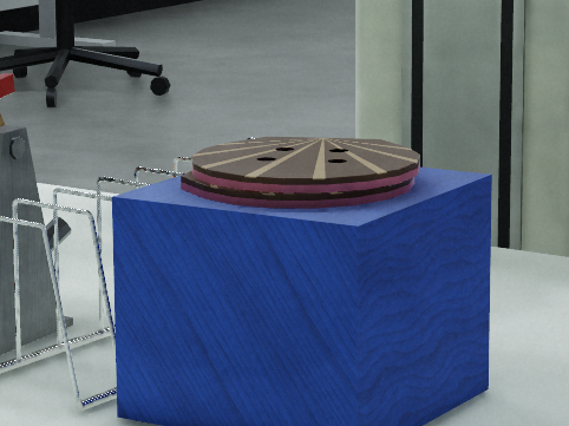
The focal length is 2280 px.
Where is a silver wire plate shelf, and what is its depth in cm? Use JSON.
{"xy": [56, 283], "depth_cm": 116.3}
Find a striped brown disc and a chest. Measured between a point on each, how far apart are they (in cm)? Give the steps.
Striped brown disc: at (262, 165), depth ≈ 112.6 cm
Chest: at (250, 366), depth ≈ 110.6 cm
Gap in the image plane ≈ 9.9 cm
Depth gap = 112.6 - 110.6 = 2.0 cm
Straight-line distance = √(gap in the image plane² + depth gap²) = √(9.9² + 2.0²) = 10.1 cm
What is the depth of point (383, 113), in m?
1.813
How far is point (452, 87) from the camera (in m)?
1.770
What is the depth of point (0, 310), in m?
1.274
